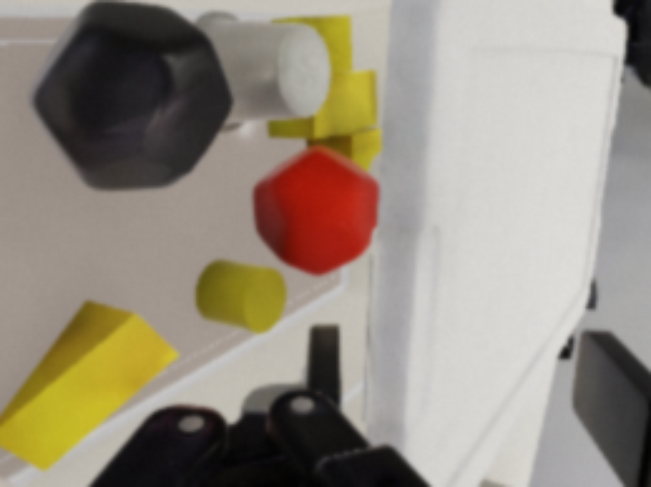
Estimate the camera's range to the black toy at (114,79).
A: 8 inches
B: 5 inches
A: 8 inches
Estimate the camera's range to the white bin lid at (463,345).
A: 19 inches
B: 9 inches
B: 9 inches
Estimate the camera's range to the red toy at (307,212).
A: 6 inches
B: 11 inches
B: 11 inches
